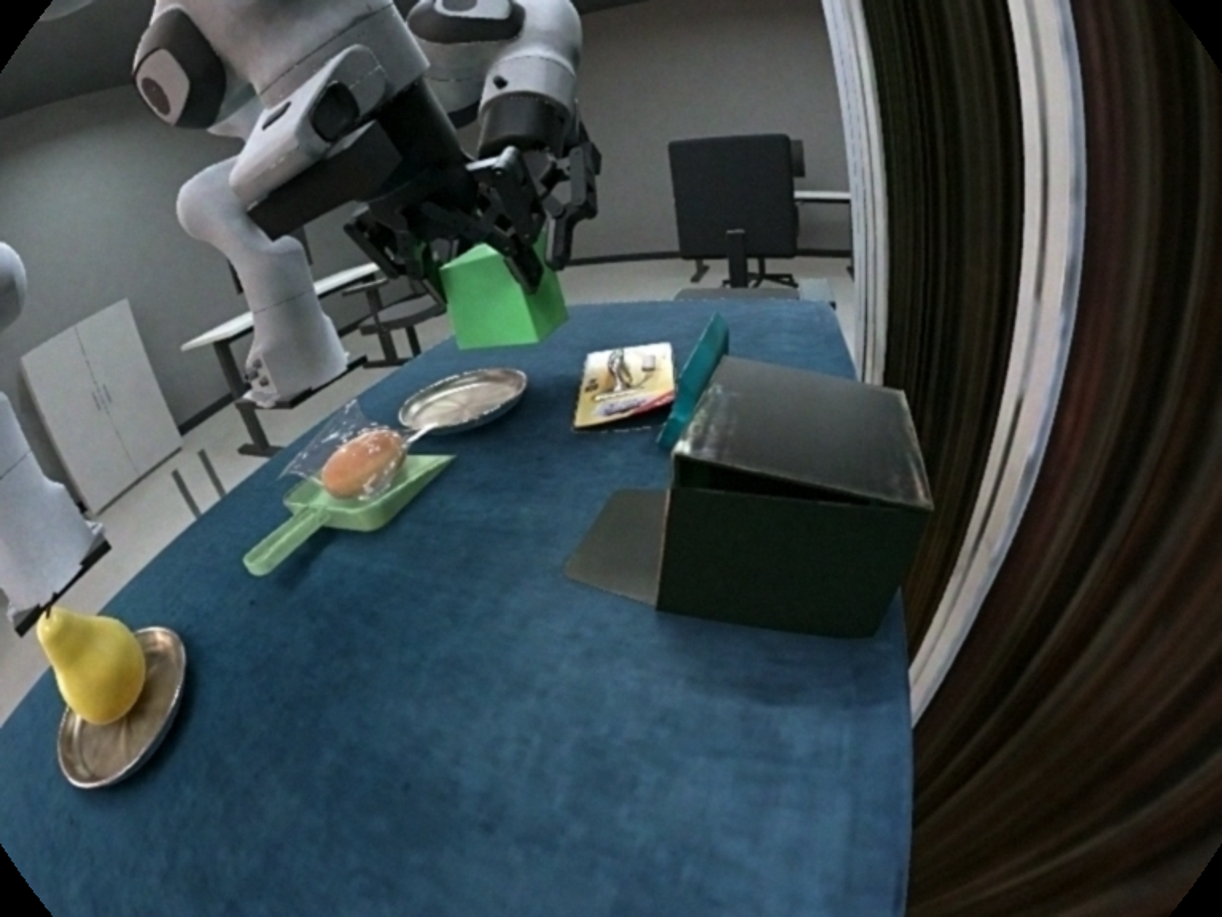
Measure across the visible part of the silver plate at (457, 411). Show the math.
Real span ≈ 13.6 cm
Edges: (399, 423), (528, 380)
Span in the image = sqrt((528 - 399)^2 + (423 - 380)^2) = 136 px
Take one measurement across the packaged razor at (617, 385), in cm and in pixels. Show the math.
Real span ≈ 9.2 cm
Edges: (579, 391), (672, 378)
Span in the image = sqrt((672 - 579)^2 + (391 - 378)^2) = 94 px
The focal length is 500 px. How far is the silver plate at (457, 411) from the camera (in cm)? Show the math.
Depth = focal length * real span / span in the image = 500 * 13.6 / 136 = 50.0 cm
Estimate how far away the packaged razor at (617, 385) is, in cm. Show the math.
Depth = focal length * real span / span in the image = 500 * 9.2 / 94 = 48.9 cm
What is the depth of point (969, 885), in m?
0.226
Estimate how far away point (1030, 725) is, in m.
0.219
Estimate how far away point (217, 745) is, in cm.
17.6
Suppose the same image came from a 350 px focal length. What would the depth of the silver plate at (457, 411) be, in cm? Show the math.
Depth = focal length * real span / span in the image = 350 * 13.6 / 136 = 35.0 cm
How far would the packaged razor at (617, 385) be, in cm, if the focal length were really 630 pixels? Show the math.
Depth = focal length * real span / span in the image = 630 * 9.2 / 94 = 61.7 cm
